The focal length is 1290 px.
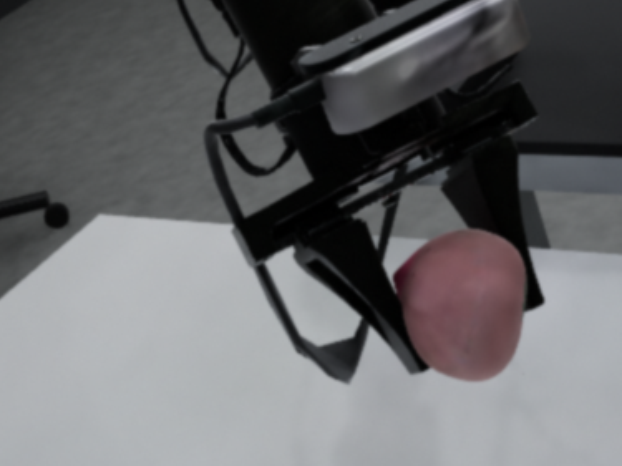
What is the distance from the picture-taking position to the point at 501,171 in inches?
21.61

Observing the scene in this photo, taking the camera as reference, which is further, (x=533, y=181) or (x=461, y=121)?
(x=533, y=181)

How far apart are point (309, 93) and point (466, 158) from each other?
99 millimetres

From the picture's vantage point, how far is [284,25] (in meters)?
0.544

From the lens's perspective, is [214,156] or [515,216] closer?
[214,156]

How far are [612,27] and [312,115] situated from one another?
0.556 metres

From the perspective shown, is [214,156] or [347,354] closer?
[214,156]

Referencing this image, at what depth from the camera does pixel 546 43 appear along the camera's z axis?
3.413 ft

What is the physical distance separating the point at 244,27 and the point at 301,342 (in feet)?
0.508

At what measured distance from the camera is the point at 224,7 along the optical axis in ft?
1.881

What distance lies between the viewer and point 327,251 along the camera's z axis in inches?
20.79

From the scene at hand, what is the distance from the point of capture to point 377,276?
21.15 inches

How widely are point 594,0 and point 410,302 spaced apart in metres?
0.628

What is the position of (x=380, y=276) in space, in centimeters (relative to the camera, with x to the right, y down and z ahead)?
(2.9, 1.8, 53.8)

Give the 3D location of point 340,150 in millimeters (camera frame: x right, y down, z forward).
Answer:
(12, -34, 536)

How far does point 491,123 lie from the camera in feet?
1.883

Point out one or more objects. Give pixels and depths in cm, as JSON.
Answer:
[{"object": "peach", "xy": [451, 289], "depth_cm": 51.8}]

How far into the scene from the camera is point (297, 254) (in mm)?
560
